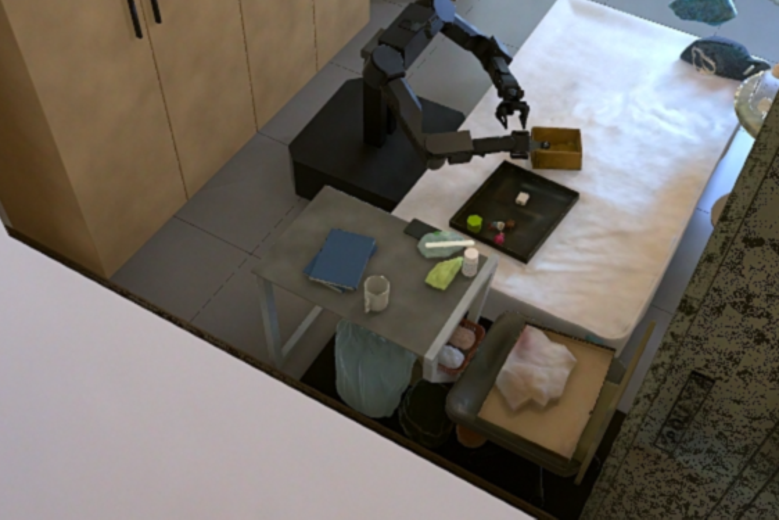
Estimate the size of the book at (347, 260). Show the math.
True span: about 15.1 cm
Endpoints: (321, 250), (364, 267)
Span in the image = sqrt((364 - 321)^2 + (267 - 250)^2) = 46 px
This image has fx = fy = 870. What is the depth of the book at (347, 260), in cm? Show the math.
Depth = focal length * true span / span in the image = 870 * 15.1 / 46 = 285.6 cm
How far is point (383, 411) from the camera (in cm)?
297.8
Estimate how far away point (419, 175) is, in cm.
350.0
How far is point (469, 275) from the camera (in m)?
2.72
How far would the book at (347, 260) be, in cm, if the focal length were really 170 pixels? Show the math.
Depth = focal length * true span / span in the image = 170 * 15.1 / 46 = 55.8 cm
